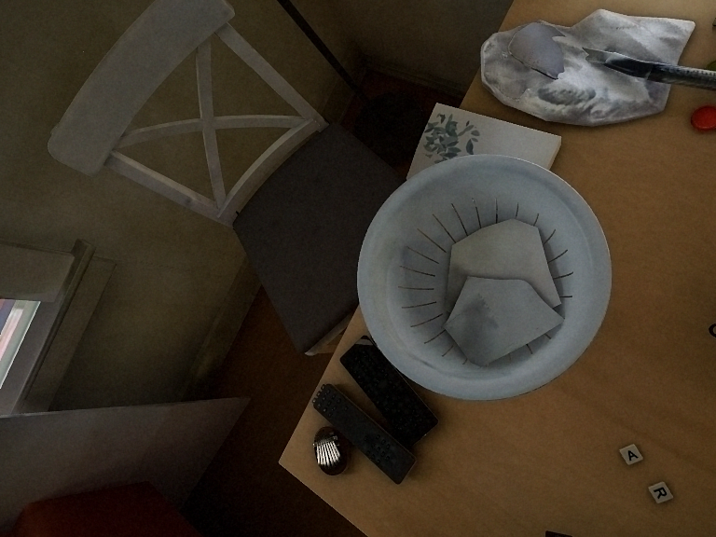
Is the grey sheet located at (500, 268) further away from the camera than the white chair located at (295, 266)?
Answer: No.
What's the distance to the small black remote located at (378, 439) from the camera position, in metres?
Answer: Around 0.642 m.
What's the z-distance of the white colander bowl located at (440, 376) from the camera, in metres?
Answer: It's roughly 0.494 m from the lens.
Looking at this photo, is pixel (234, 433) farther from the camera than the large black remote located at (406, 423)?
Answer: Yes.
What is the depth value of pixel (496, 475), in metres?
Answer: Approximately 0.602 m.
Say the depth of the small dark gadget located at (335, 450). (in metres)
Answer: The camera is 0.666 m from the small dark gadget located at (335, 450).
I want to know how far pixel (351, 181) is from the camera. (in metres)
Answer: Roughly 1.021 m from the viewpoint.
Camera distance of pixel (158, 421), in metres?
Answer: The depth is 1.302 m.
